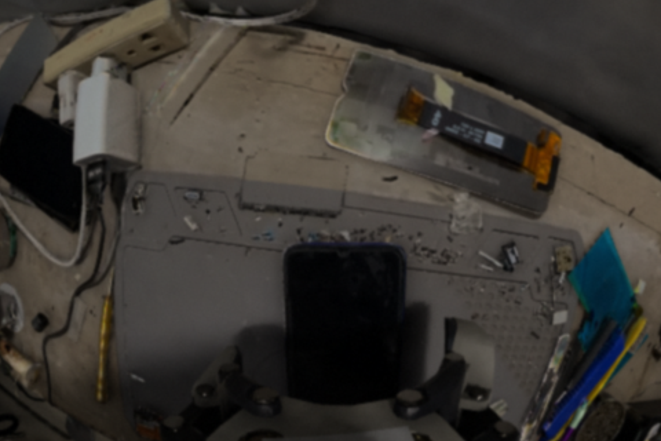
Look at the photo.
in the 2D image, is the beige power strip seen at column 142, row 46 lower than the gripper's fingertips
No.
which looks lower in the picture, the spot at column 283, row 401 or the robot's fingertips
The spot at column 283, row 401.
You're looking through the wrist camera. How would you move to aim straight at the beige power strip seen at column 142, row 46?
Left 0.136m, up 0.194m.
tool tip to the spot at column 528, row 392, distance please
About 0.170m.
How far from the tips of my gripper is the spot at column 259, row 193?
About 0.112m.
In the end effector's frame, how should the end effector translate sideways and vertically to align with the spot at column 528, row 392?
Right 0.150m, down 0.064m.
